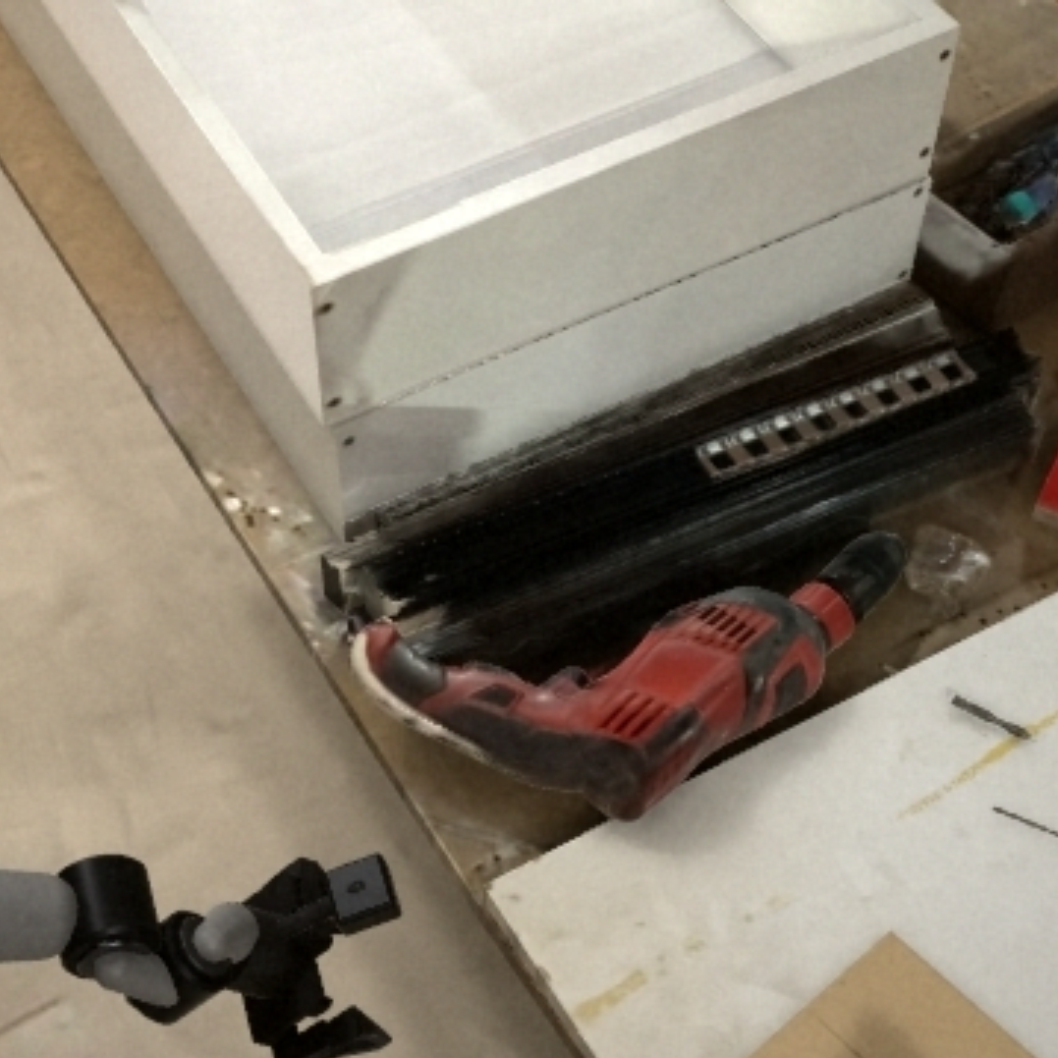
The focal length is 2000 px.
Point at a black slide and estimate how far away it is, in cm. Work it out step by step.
Pixel: (573, 620)
Opposite edges: (721, 519), (743, 574)
Apparent span = √((743 − 721)² + (574 − 519)²) = 59 px
Real span ≈ 4.0 cm
Distance from the camera = focal length × real span / apparent span = 2000 × 4.0 / 59 = 135.6 cm
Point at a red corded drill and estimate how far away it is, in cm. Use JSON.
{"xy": [685, 685], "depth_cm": 117.2}
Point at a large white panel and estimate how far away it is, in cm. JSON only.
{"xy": [708, 953], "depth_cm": 111.9}
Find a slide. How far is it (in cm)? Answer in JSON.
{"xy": [838, 458], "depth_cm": 130.7}
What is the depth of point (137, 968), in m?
1.228
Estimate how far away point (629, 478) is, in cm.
129.7
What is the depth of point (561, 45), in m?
1.449
